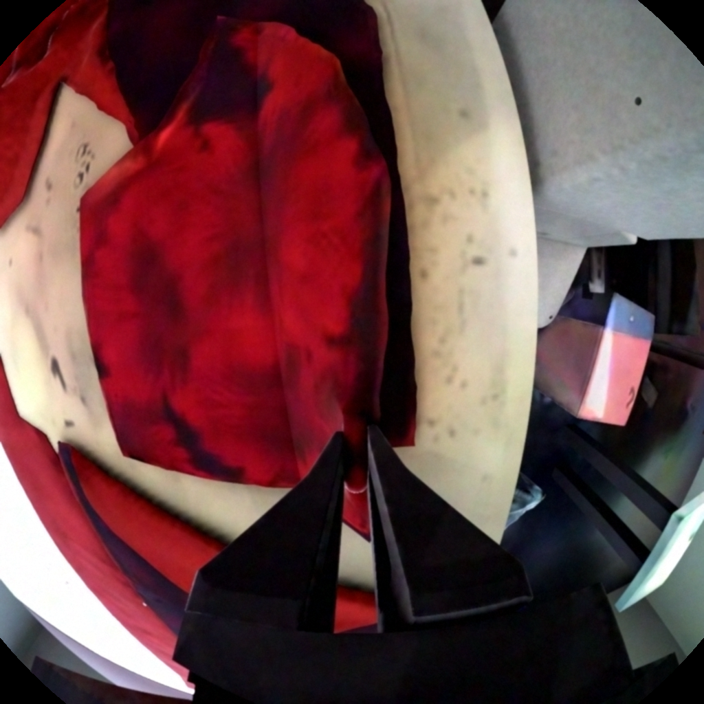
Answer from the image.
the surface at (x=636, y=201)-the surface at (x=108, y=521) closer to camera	The surface at (x=636, y=201).
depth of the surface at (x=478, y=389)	16.2 cm.
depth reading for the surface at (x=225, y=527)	18.9 cm.
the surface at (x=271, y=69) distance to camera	10.8 cm.
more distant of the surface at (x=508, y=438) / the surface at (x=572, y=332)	The surface at (x=572, y=332).
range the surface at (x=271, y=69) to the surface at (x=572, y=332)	78.2 cm.
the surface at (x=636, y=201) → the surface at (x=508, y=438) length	16.5 cm.
